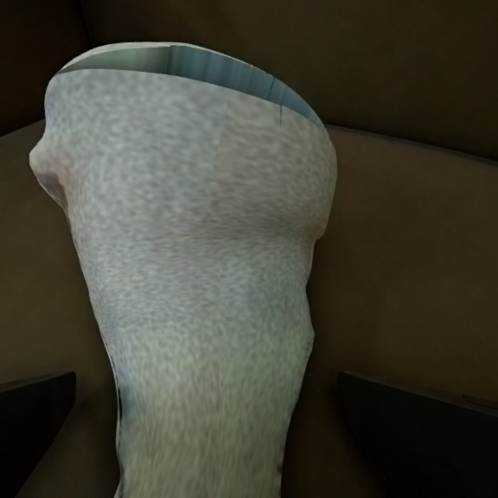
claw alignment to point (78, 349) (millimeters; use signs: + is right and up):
(-49, 9)
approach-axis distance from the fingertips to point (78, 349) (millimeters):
14
